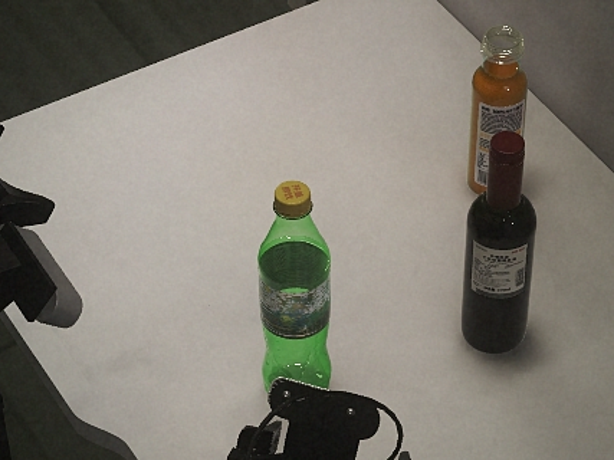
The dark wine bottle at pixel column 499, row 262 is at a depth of 180 cm.
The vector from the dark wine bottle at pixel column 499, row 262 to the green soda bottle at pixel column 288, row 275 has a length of 20 cm.
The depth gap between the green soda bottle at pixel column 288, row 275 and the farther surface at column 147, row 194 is 32 cm.
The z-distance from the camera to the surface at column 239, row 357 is 189 cm.
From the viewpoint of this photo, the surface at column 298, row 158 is 208 cm away.
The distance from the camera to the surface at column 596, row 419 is 184 cm.
